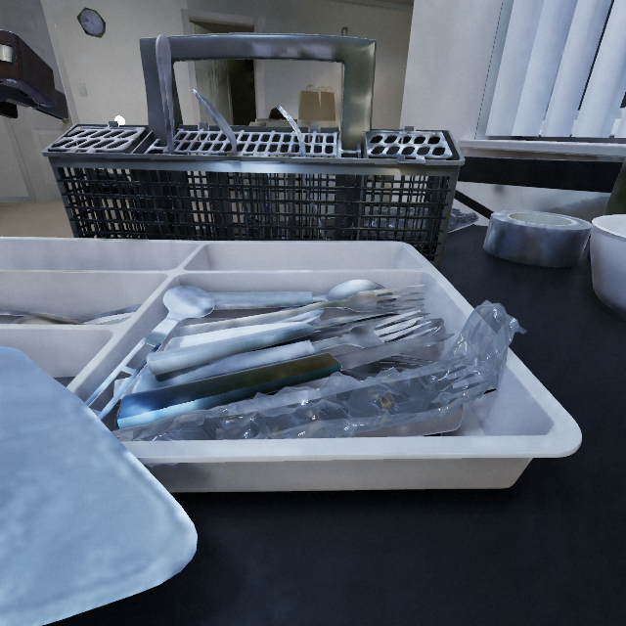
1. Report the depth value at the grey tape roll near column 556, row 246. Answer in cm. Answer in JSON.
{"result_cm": 43.8}
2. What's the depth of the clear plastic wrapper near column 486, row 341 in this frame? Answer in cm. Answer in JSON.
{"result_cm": 18.4}
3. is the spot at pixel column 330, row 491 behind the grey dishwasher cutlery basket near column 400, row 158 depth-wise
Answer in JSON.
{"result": false}
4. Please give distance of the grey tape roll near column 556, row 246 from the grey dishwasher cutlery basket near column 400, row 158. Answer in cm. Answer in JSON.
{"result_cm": 24.1}
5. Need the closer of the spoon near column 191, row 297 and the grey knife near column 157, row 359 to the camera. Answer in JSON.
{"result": "grey knife"}
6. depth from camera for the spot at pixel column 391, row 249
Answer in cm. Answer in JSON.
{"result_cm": 38.4}
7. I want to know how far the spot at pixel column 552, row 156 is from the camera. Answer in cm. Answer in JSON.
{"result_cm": 74.0}
